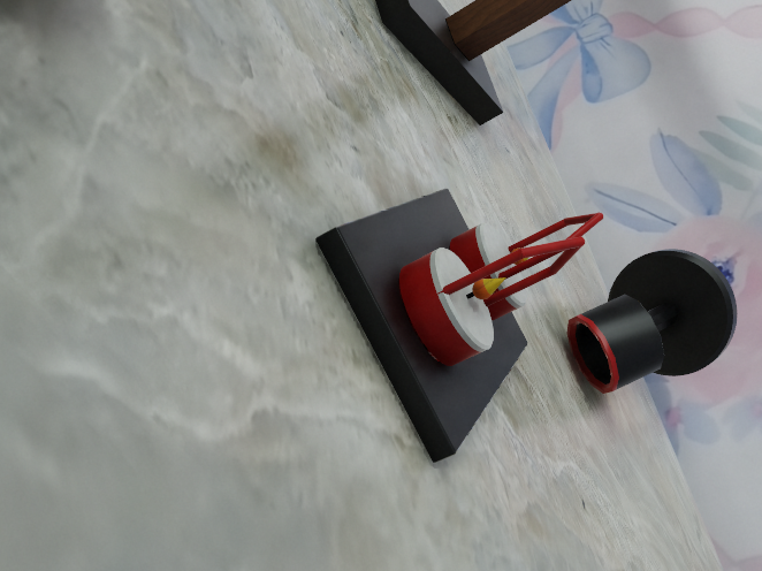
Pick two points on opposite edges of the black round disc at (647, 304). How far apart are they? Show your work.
Physical size ~ 8.4 cm
Endpoints: (637, 258), (664, 375)
Apparent size = sqrt((664 - 637)**2 + (375 - 258)**2) = 120 px
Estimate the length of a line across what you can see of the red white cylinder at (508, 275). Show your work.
Physical size ~ 6.2 cm
Endpoints: (411, 325), (584, 238)
Apparent size = sqrt((584 - 411)**2 + (325 - 238)**2) = 194 px
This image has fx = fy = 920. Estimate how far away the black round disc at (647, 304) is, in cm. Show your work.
Distance from the camera = focal length * physical size / apparent size = 920 * 8.4 / 120 = 64.4 cm
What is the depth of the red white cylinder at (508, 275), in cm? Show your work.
Distance from the camera = focal length * physical size / apparent size = 920 * 6.2 / 194 = 29.4 cm
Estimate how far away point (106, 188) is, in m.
0.202
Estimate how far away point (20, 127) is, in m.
0.186
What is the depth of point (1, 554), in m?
0.139
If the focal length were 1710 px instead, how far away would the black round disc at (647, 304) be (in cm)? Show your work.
Distance from the camera = focal length * physical size / apparent size = 1710 * 8.4 / 120 = 119.7 cm
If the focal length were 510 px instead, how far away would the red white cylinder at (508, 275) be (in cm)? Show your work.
Distance from the camera = focal length * physical size / apparent size = 510 * 6.2 / 194 = 16.3 cm
